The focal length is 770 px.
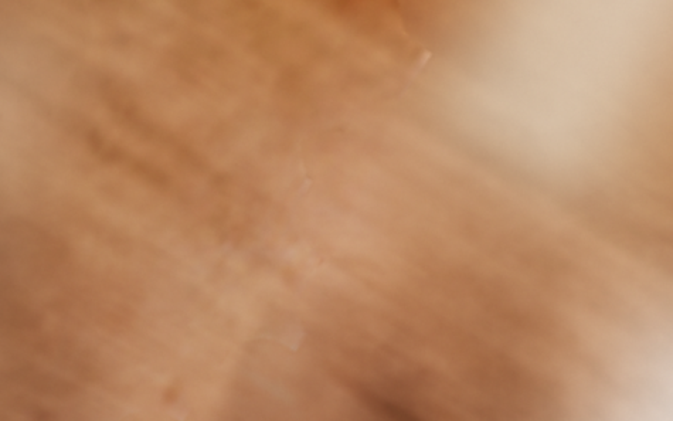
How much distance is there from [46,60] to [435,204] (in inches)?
2.68

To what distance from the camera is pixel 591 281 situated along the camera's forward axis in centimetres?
13.3

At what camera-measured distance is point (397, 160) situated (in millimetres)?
128

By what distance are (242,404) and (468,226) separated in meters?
0.05

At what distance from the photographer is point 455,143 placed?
0.416ft

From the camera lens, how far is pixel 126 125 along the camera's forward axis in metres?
0.13

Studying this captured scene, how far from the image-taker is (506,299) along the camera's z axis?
0.13 m

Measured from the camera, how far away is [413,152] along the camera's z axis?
0.13m

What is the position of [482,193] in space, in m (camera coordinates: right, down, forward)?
(0.024, -0.003, 0.129)

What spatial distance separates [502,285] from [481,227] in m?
0.01

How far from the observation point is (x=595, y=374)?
0.453 ft

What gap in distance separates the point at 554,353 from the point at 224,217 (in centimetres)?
6.3

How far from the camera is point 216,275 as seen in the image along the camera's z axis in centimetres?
13.5

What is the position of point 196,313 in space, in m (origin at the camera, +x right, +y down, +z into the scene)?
(-0.025, 0.018, 0.137)

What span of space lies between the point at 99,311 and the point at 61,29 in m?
0.05

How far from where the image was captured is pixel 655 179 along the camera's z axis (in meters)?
0.13

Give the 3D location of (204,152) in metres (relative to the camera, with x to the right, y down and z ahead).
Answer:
(-0.022, -0.010, 0.129)
